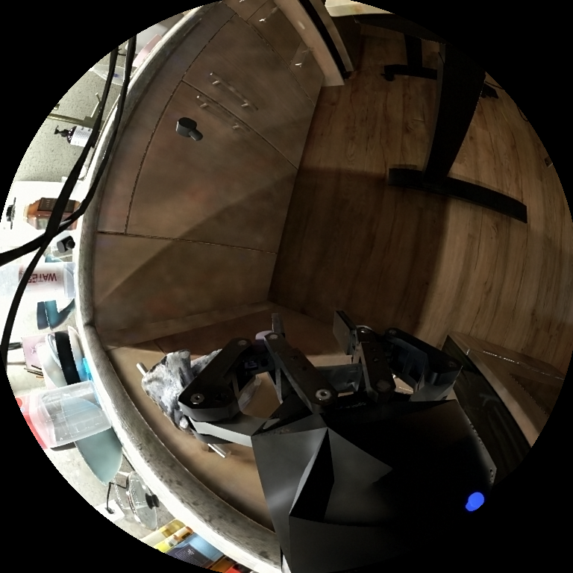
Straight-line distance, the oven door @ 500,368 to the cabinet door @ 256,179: 94 centimetres.
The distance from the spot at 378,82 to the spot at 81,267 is 150 centimetres.
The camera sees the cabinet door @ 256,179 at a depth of 62 centimetres.
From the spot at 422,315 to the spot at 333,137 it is 94 centimetres.
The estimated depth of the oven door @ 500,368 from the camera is 28 centimetres.
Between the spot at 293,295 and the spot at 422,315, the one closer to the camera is the spot at 422,315.
